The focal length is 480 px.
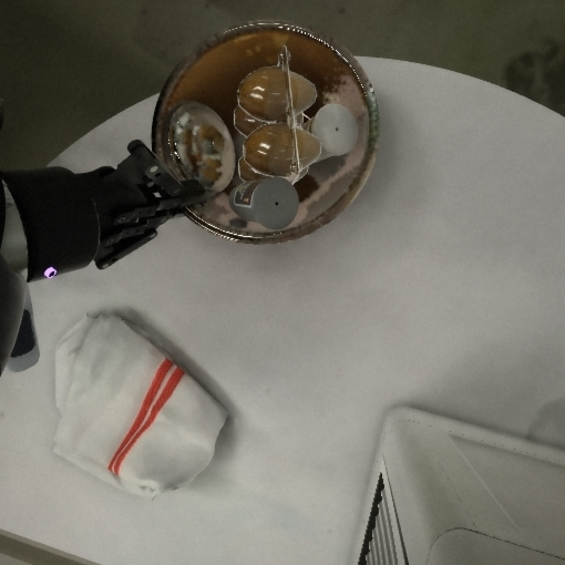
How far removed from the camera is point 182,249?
520 millimetres

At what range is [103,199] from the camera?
33.6cm

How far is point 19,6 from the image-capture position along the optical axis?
1377mm

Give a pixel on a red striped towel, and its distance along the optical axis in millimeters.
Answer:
(158,444), 465 millimeters

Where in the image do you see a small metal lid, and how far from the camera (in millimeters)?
[202, 127], 448 millimeters

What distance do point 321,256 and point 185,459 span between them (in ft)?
0.785

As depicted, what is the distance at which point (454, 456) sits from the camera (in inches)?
13.05

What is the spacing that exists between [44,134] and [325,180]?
3.818ft

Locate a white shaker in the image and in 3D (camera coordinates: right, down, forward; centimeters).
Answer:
(343, 126), at (5.4, -13.7, 42.5)

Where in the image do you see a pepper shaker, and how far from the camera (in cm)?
(266, 197), 40.5 cm

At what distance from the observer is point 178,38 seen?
4.300 ft

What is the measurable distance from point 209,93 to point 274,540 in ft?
1.475

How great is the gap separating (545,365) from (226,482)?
0.338 m

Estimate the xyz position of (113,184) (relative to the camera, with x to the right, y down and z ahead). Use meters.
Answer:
(-0.117, -0.068, 0.334)

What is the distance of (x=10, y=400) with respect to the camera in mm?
538

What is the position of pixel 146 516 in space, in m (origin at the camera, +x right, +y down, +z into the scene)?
(-0.143, 0.247, 0.510)

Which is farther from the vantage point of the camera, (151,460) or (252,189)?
(151,460)

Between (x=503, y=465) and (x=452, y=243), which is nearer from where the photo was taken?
(x=503, y=465)

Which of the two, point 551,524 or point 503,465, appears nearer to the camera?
point 551,524

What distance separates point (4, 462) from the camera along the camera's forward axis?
0.535 m

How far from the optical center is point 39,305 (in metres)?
0.539
